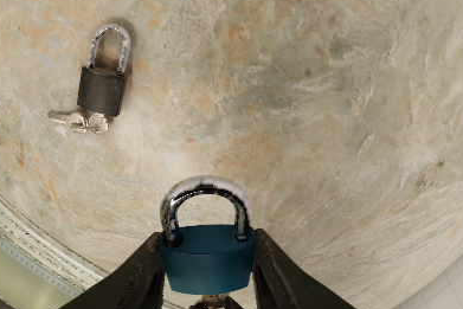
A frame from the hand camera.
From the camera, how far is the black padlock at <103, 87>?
136 mm
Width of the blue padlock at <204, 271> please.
36 mm
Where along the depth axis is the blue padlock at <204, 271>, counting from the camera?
85 mm
